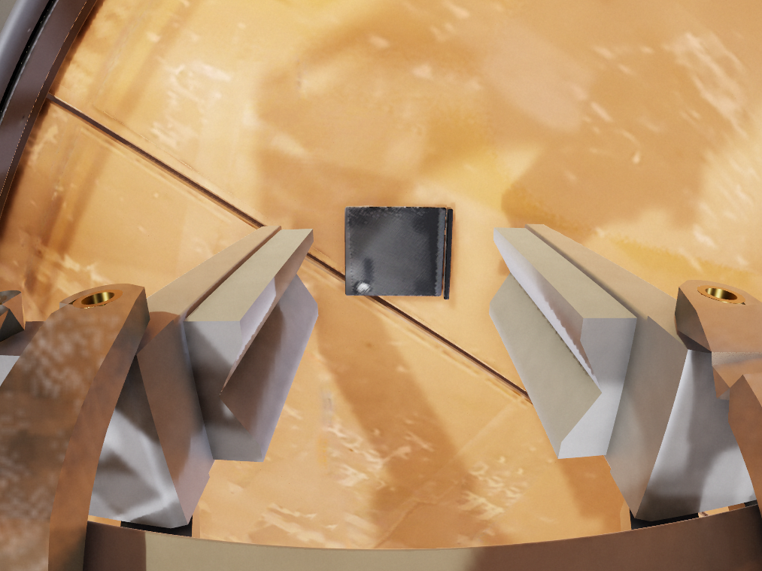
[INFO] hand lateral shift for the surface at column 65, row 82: left: 96 mm
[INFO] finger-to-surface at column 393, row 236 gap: 14 mm
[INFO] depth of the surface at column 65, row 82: 102 mm
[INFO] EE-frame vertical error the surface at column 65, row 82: up: 55 mm
